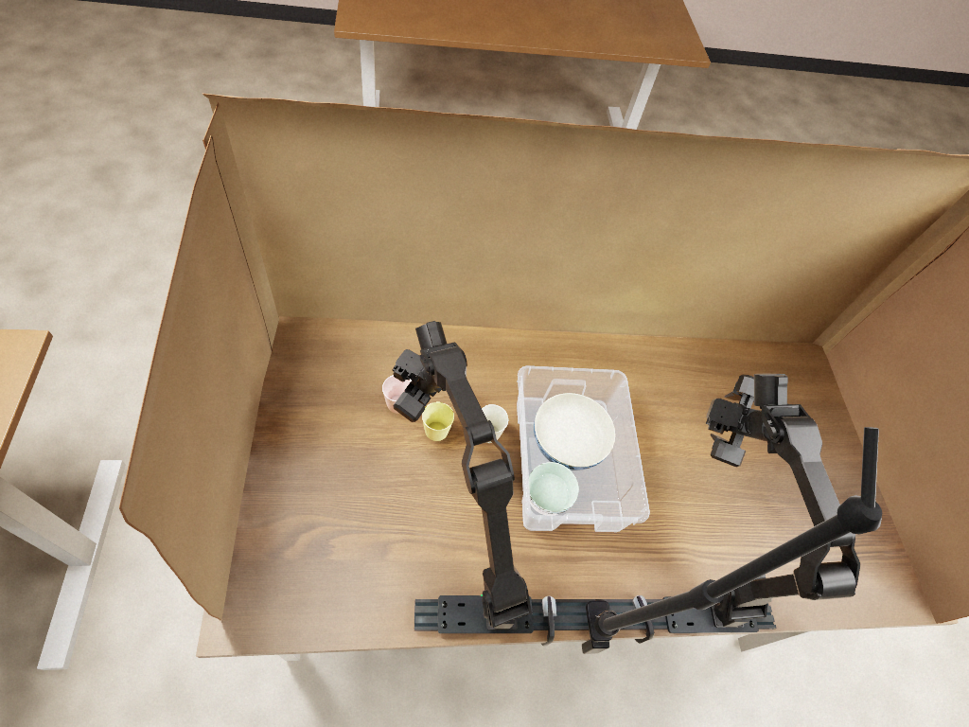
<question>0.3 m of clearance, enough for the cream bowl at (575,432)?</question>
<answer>yes</answer>
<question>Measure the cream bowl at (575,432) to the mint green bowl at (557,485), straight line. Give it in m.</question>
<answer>Estimated: 0.16 m.</answer>
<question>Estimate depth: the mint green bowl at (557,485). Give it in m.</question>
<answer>Somewhere near 1.45 m.</answer>
